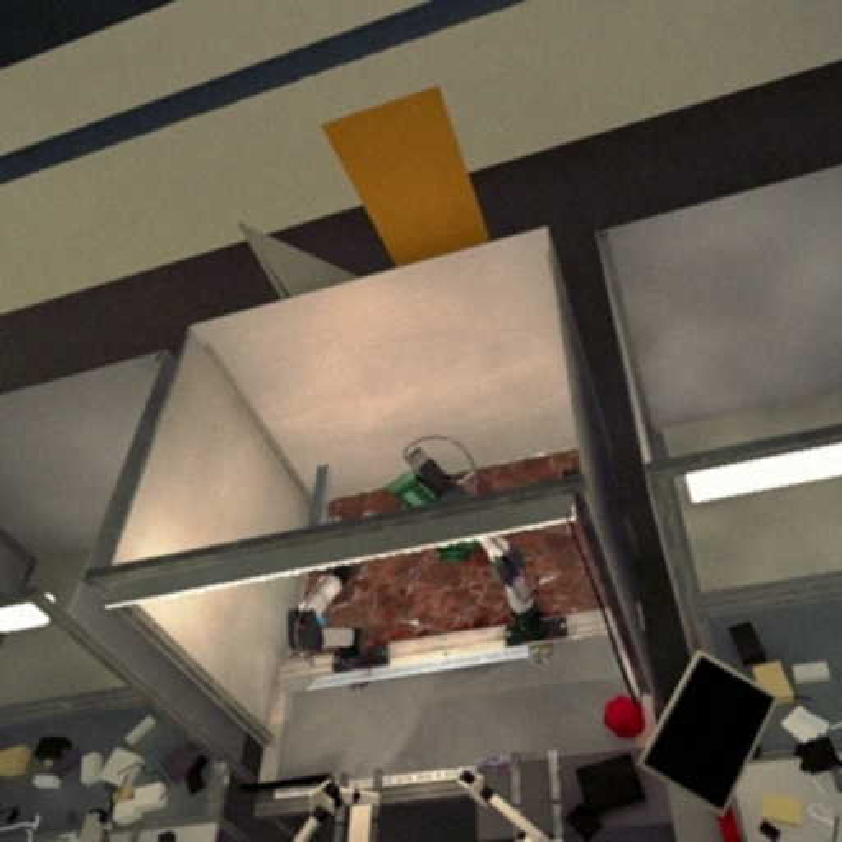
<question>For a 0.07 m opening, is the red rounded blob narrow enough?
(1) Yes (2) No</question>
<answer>(2) No</answer>
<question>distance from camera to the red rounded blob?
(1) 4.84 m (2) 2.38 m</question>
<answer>(2) 2.38 m</answer>
